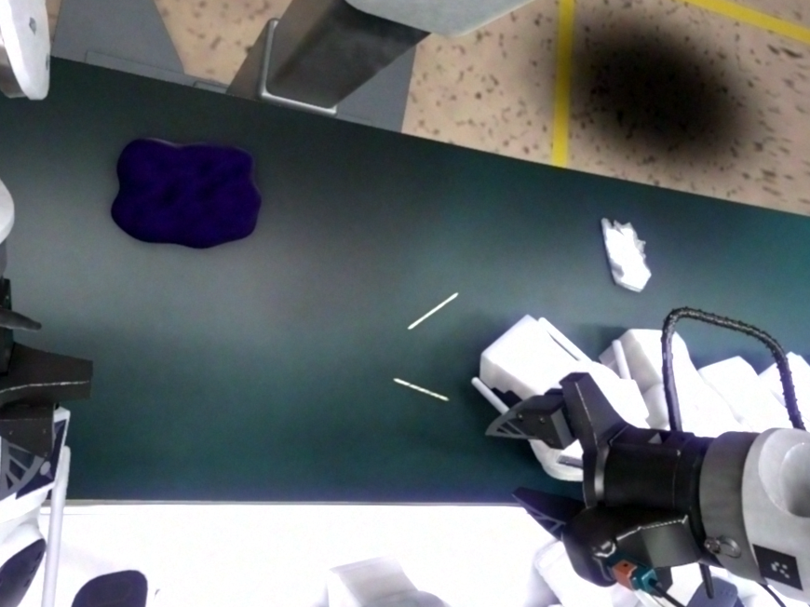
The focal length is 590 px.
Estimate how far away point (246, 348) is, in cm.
62.7
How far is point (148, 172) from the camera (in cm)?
58.1
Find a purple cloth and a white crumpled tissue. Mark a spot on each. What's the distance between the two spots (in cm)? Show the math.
Purple cloth: at (216, 179), depth ≈ 60.3 cm
White crumpled tissue: at (630, 261), depth ≈ 78.9 cm
Offset across the image ≈ 52.2 cm
Depth offset = 78.9 - 60.3 = 18.6 cm
Total distance = sqrt(offset across the image^2 + depth offset^2) = sqrt(52.2^2 + 18.6^2) = 55.4 cm
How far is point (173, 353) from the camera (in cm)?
60.2
